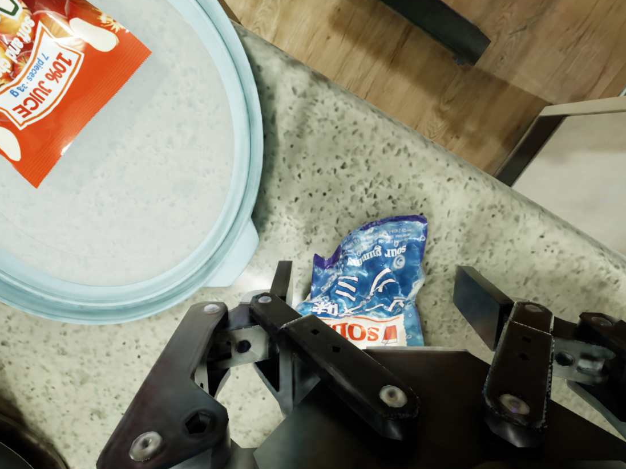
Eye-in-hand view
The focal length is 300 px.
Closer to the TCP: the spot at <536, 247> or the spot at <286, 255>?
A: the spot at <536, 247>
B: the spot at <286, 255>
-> B
